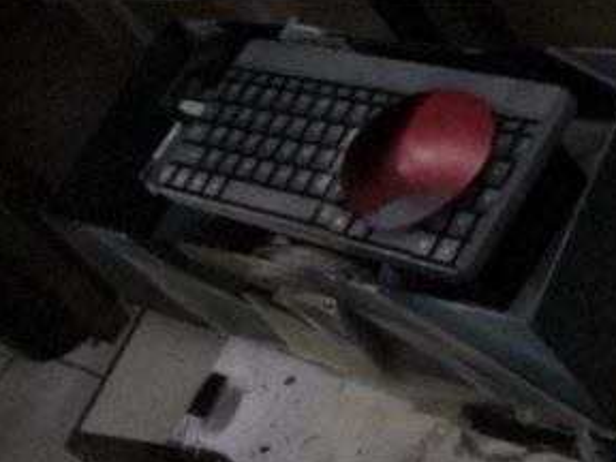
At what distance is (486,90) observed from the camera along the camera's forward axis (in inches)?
37.41

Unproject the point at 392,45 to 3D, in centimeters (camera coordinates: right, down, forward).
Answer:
(5.6, -12.2, 106.9)

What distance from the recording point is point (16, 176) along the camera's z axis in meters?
1.804

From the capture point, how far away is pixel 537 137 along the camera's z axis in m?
0.904

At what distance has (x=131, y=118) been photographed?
122.8 cm

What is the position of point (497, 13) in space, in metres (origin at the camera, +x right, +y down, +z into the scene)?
(0.187, -0.215, 1.599)

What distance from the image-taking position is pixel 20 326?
184.1 cm

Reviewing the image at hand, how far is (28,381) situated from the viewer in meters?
1.897

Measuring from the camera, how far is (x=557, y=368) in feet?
2.876

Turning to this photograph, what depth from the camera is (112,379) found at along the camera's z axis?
3.949 ft
